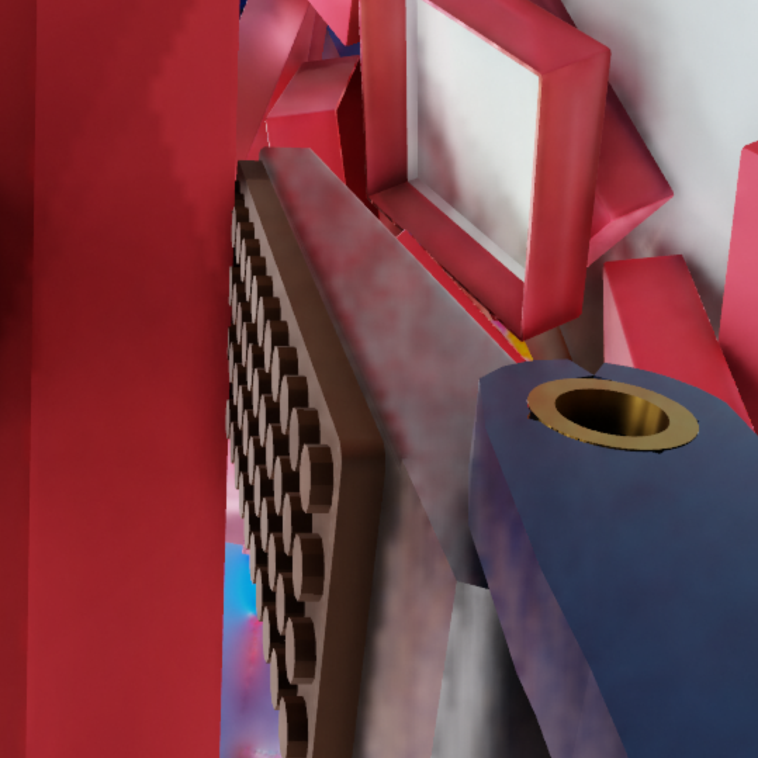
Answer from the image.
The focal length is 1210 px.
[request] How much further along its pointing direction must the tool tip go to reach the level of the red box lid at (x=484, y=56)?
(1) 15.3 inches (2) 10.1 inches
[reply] 2
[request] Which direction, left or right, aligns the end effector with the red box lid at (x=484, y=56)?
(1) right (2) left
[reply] 1
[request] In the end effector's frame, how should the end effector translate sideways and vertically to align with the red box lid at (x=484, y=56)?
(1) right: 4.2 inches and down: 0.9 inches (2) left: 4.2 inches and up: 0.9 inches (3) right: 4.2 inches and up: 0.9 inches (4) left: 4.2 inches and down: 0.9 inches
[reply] 1
